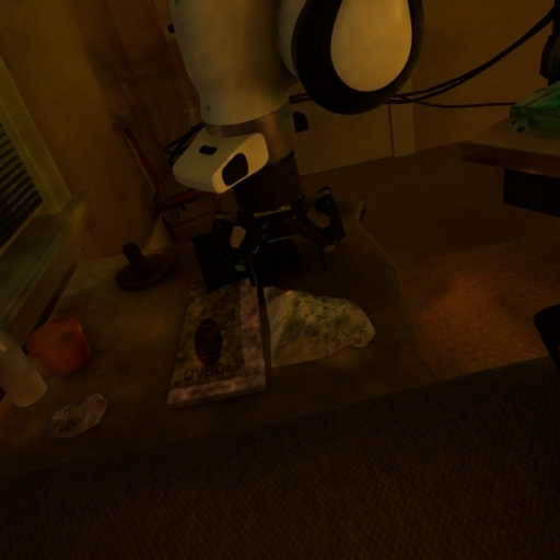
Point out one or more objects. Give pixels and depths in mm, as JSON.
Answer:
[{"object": "flat rectangular slab", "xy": [206, 345], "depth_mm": 610}, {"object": "orange container", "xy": [58, 351], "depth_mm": 609}, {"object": "brown stand", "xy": [133, 270], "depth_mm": 793}, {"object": "crumpled off-white sheet", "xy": [312, 330], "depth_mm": 581}]

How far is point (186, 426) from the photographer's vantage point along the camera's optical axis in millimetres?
519

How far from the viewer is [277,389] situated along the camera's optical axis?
534 millimetres

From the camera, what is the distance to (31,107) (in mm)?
1231

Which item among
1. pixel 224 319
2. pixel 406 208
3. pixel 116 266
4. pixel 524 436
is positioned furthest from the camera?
pixel 406 208

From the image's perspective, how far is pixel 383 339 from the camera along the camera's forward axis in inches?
22.19

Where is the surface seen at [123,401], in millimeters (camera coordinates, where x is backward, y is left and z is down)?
(-571, 192, 149)

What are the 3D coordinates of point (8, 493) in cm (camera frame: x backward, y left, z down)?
(-36.4, 21.2, 16.7)

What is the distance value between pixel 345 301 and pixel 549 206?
11.79 inches

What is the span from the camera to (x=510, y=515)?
252 mm

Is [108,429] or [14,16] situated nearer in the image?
[108,429]

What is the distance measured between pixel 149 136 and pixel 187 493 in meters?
2.196

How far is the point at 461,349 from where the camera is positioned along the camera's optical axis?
1.309m

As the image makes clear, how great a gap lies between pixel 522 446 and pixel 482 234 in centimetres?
160.8

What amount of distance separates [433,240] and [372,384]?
4.543 ft

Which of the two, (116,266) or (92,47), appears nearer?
(116,266)

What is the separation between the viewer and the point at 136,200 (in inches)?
74.19

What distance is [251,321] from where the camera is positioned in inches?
24.85
